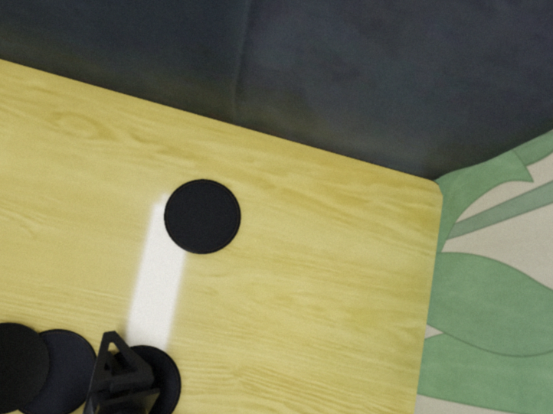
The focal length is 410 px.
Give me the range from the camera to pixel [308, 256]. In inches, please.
25.5 inches
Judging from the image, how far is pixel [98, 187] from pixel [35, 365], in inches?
9.9 inches
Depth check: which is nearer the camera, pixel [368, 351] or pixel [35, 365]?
Pixel [35, 365]
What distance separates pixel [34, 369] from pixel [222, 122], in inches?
17.1 inches
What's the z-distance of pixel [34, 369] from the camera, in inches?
21.5 inches
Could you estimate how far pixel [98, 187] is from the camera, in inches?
24.0 inches
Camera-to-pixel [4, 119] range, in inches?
23.8 inches
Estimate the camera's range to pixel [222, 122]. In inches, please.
26.0 inches
